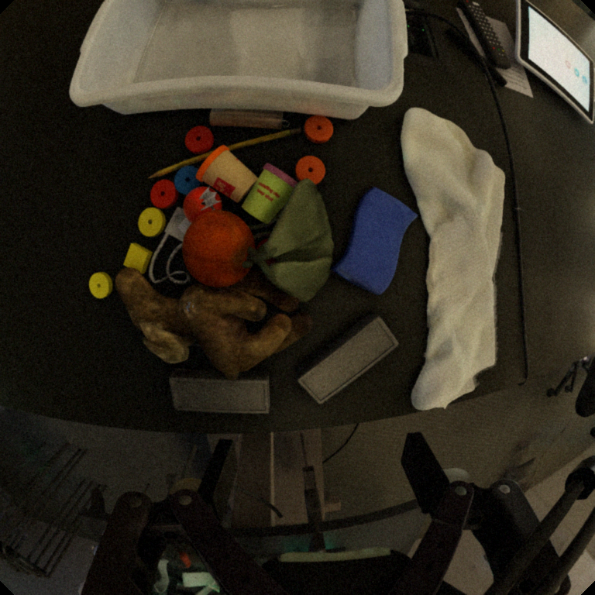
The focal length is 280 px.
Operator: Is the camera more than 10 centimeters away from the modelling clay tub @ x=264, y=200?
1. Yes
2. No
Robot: 1. Yes
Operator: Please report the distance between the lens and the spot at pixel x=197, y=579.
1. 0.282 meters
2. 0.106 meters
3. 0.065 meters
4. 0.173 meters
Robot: 1. 0.282 meters
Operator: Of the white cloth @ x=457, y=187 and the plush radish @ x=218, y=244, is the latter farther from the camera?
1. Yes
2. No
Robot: 2. No
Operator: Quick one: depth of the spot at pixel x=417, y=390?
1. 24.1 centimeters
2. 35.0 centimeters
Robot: 2. 35.0 centimeters
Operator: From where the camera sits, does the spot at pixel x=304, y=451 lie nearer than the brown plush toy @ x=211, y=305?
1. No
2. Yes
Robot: 1. No
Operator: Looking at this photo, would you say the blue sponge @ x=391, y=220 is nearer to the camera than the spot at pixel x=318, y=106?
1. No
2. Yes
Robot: 1. No
